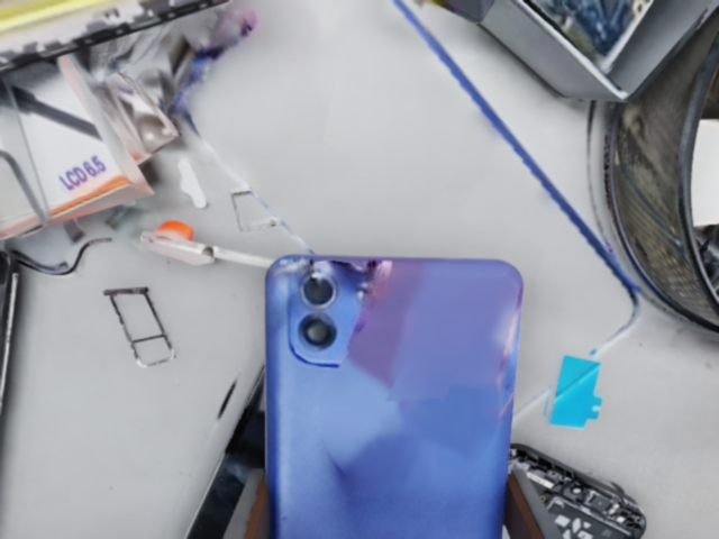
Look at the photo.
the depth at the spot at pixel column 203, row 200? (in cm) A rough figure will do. 17 cm.
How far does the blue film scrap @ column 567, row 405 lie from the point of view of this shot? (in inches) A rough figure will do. 8 in.
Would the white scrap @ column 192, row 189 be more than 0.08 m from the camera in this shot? Yep.
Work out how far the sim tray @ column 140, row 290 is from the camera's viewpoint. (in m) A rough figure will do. 0.18 m.
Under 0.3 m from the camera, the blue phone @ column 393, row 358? Yep.
